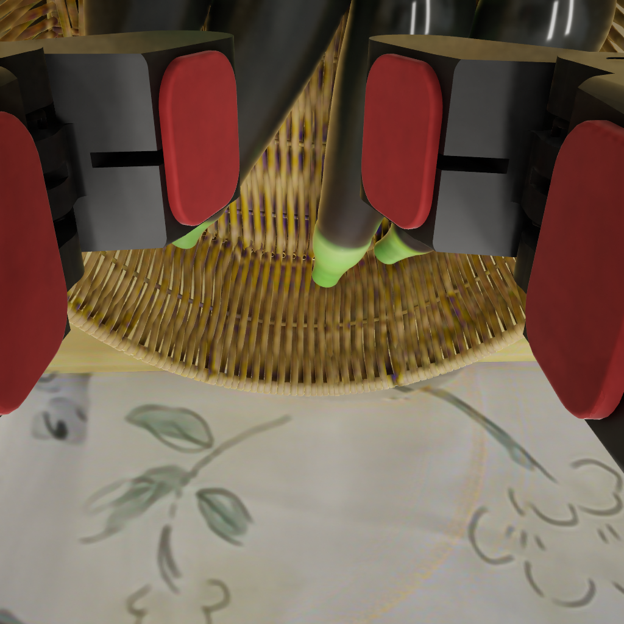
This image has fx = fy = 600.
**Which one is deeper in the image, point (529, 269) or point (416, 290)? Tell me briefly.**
Looks like point (416, 290).

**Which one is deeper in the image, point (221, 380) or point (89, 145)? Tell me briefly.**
Looks like point (221, 380).

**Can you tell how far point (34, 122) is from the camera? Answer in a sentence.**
It's roughly 11.1 centimeters from the lens.

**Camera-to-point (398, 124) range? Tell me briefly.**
About 12.6 centimeters from the camera.

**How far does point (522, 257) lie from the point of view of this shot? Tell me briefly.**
11.5 centimeters, roughly.

